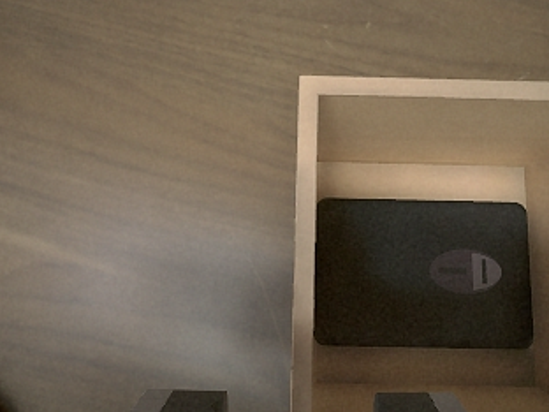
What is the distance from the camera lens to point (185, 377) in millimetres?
201

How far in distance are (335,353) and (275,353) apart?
0.028 metres

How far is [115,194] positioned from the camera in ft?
0.702

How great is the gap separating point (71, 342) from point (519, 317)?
20.4 centimetres

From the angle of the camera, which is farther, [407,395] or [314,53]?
[314,53]

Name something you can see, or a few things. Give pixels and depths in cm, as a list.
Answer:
- flat black rectangle (419, 289): 18.9 cm

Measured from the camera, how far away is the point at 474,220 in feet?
0.627

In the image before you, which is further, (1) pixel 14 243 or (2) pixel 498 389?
(1) pixel 14 243

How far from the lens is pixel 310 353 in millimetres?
112

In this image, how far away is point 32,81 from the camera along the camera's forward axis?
22.5cm

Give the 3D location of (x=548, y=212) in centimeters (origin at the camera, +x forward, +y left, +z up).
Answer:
(17.6, -11.9, -0.3)

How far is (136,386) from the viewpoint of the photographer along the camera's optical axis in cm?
20.2

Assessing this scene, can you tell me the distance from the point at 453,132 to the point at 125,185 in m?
0.152

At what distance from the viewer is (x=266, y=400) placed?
7.74 inches

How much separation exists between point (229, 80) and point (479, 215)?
13.8 cm

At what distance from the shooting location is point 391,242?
0.193m

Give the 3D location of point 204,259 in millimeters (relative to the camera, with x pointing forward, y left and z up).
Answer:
(207, 32, -25)

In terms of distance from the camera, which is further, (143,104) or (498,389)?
(143,104)
